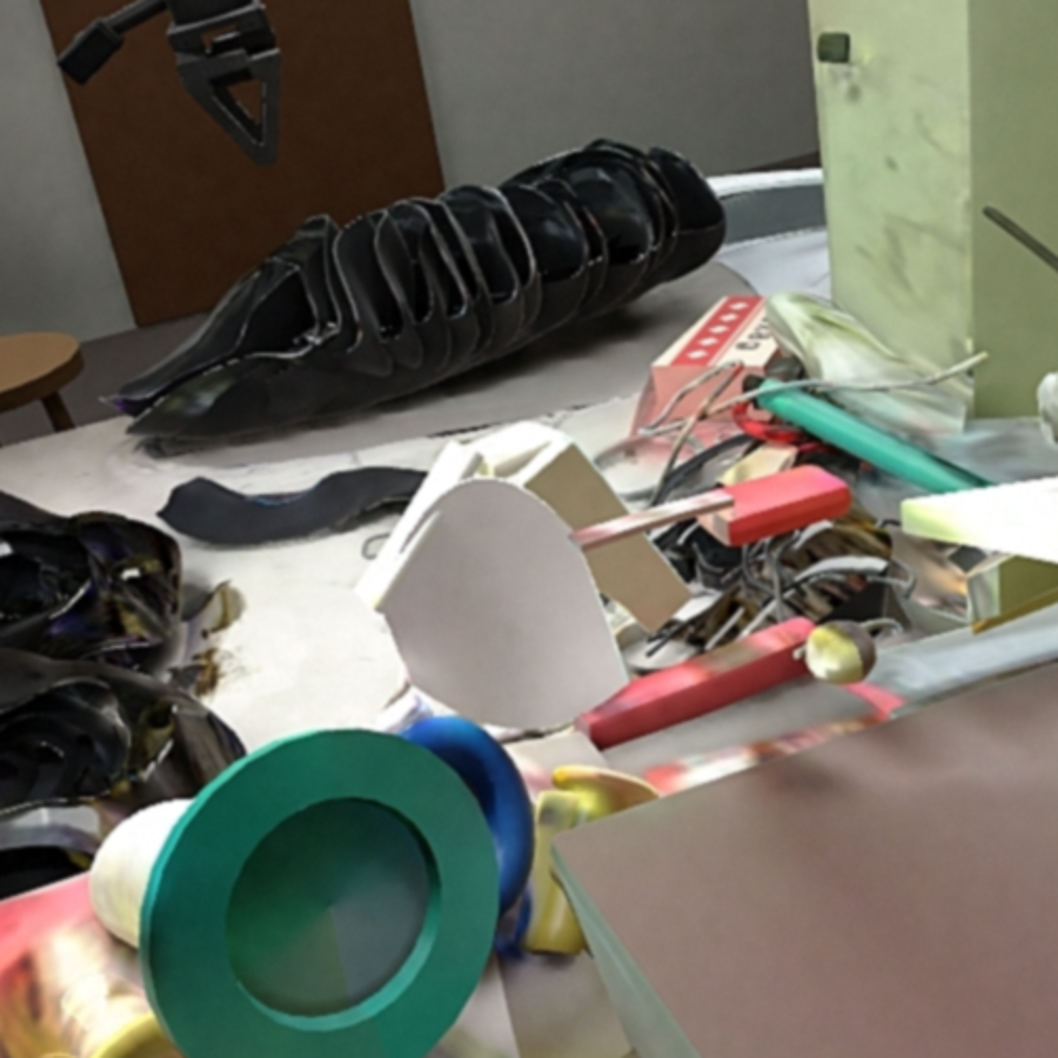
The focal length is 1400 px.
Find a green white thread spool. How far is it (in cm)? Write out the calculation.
Location: (369, 955)
Opposite edges: (149, 1007), (489, 828)
Span in pixels = √((489 − 149)² + (1007 − 828)²) = 384 px
True span ≈ 9.5 cm
Depth = focal length × true span / span in pixels = 1400 × 9.5 / 384 = 34.6 cm
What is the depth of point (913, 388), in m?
0.82
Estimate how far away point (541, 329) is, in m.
1.13
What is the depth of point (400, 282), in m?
1.06
